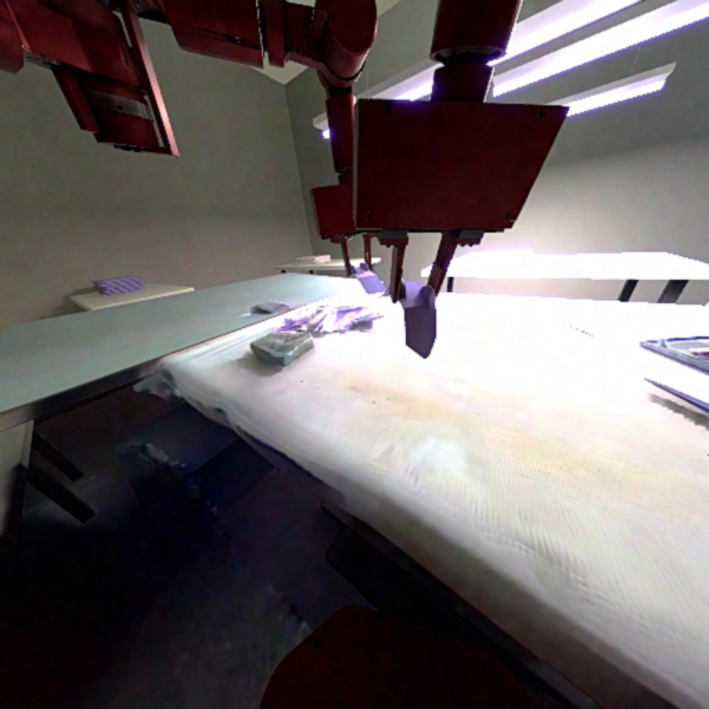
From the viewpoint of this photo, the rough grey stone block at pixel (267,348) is 45.0 cm away.
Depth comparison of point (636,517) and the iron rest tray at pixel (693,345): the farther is the iron rest tray at pixel (693,345).
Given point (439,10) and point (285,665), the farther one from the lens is point (285,665).
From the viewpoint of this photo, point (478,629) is 57.8 cm away.
